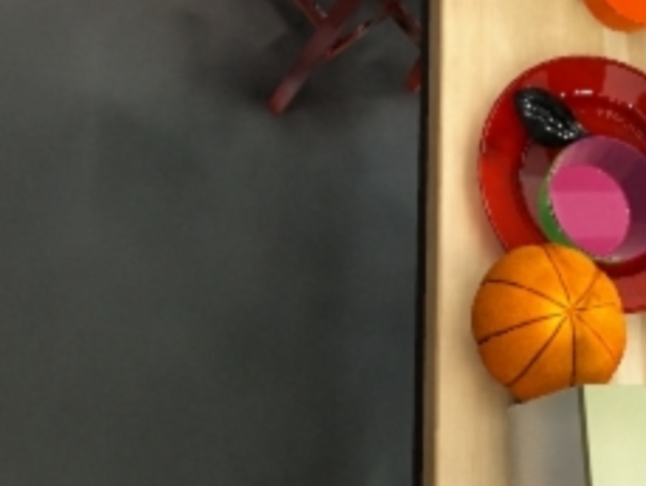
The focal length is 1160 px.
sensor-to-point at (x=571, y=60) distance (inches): 45
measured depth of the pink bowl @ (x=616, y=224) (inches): 44
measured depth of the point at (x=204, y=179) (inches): 81
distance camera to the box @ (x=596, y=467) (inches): 35
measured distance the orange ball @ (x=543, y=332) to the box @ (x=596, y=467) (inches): 5
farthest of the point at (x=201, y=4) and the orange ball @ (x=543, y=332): point at (x=201, y=4)
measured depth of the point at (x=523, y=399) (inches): 40
